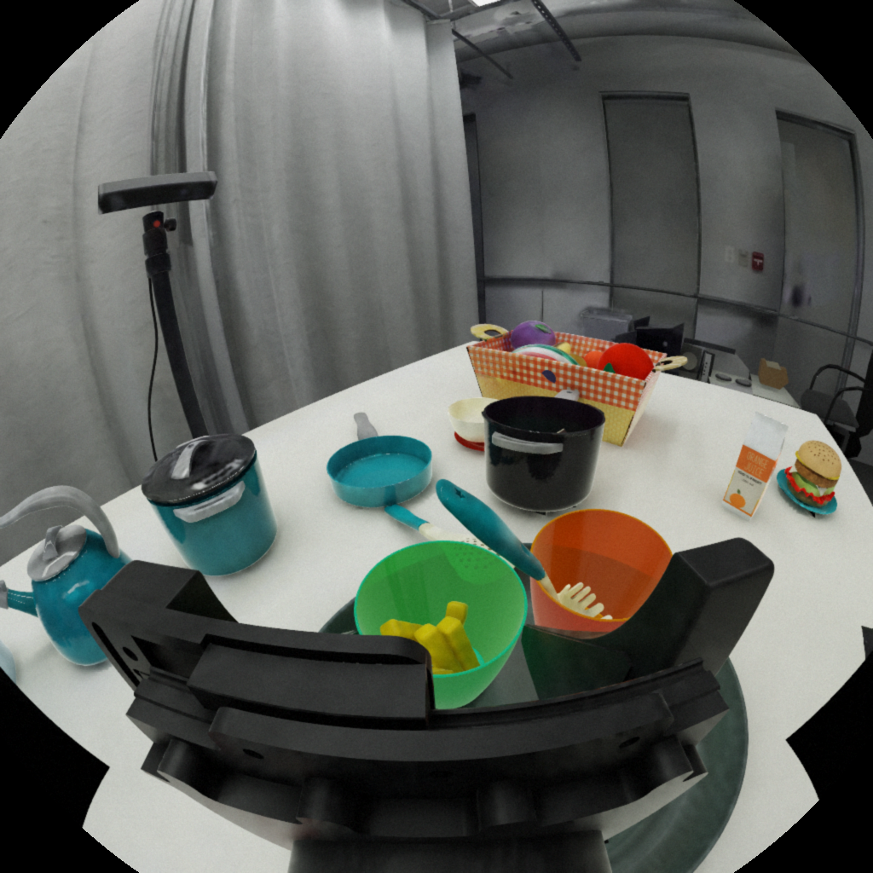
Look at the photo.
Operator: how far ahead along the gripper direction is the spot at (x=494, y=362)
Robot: ~39.2 cm
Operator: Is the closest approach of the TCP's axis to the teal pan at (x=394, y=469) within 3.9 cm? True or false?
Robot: false
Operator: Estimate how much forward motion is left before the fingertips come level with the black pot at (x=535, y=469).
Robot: ~15.8 cm
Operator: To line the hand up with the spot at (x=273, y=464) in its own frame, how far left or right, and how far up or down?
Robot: left by 20.9 cm; down by 4.0 cm
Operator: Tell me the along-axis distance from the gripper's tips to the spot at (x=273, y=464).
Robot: ~30.0 cm
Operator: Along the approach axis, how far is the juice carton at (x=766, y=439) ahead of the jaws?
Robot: ~11.9 cm
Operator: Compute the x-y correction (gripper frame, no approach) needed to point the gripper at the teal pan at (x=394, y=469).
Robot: left by 4.6 cm; down by 3.2 cm
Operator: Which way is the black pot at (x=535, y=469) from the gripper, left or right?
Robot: right
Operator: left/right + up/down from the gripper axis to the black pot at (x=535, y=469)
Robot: right by 8.2 cm; up by 1.4 cm
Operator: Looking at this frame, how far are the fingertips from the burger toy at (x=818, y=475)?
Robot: ~44.4 cm
